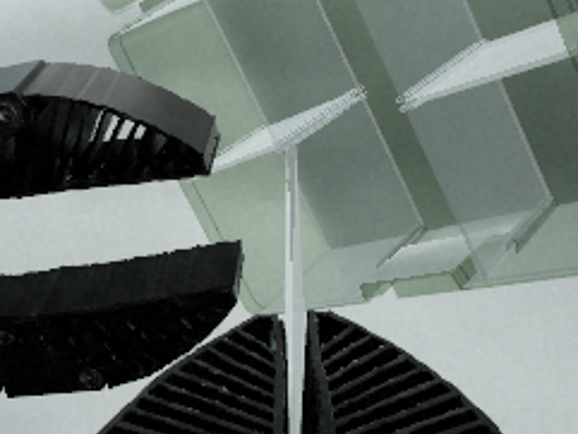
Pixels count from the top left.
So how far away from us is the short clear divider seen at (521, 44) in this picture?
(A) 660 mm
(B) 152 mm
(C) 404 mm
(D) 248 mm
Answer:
D
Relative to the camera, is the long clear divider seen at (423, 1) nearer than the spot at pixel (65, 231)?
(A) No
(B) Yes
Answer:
B
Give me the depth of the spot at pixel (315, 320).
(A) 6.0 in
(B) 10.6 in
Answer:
A
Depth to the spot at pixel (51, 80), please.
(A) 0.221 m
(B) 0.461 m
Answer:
A
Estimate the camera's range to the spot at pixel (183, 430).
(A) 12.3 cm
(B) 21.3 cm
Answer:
A
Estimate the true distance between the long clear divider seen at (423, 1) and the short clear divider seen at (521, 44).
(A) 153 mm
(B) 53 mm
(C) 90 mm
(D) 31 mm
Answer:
D
